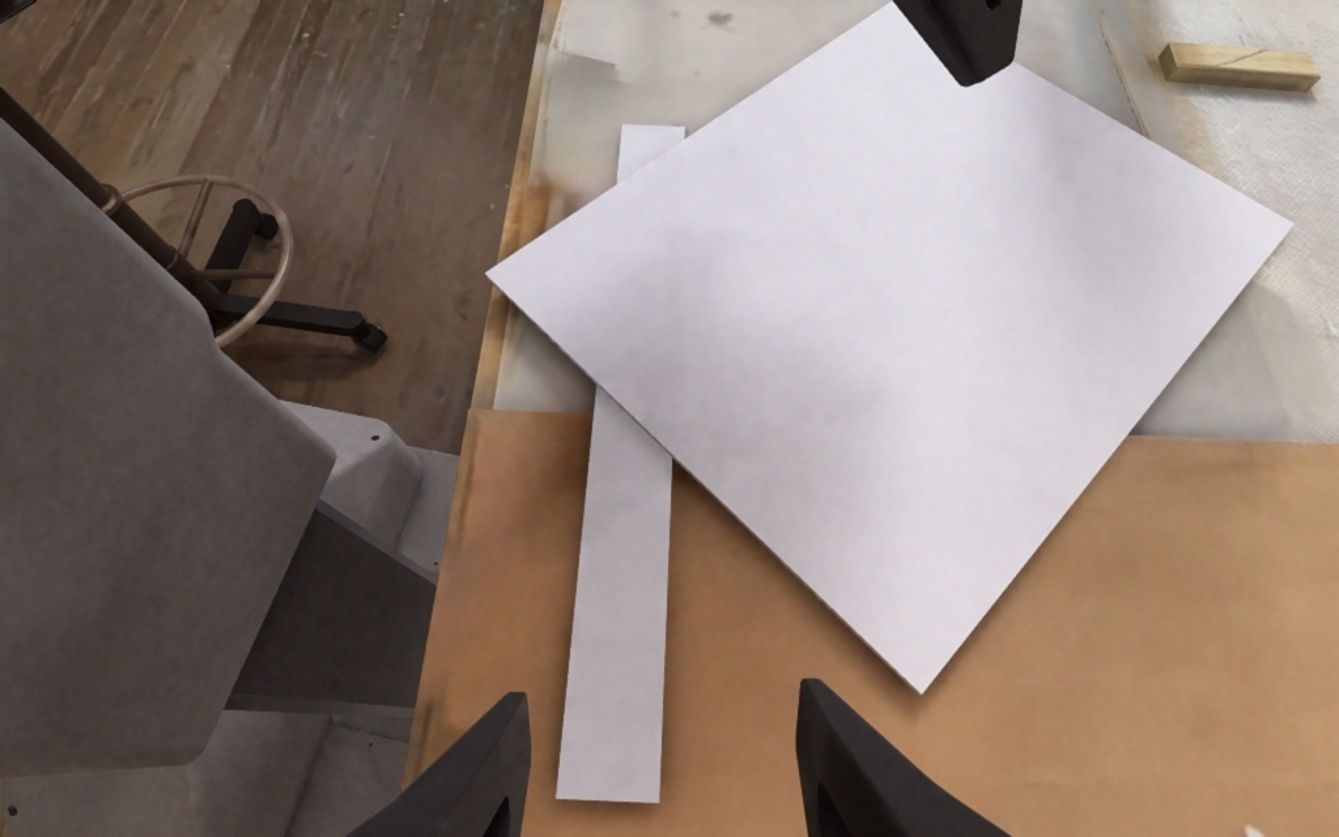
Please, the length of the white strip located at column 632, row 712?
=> approximately 9 centimetres
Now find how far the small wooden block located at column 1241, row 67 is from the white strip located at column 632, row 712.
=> approximately 33 centimetres
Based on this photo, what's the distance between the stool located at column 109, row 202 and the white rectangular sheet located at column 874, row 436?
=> approximately 116 centimetres
